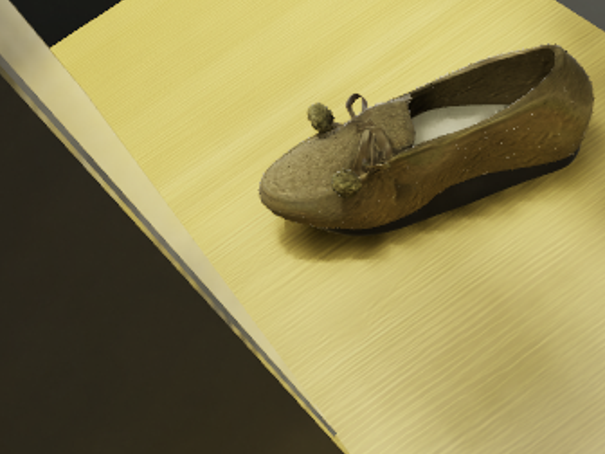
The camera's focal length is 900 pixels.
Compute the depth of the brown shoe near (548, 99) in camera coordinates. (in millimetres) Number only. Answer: 557
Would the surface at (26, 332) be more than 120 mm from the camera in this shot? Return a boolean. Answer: True
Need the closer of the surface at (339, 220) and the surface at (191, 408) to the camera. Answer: surface at (191, 408)
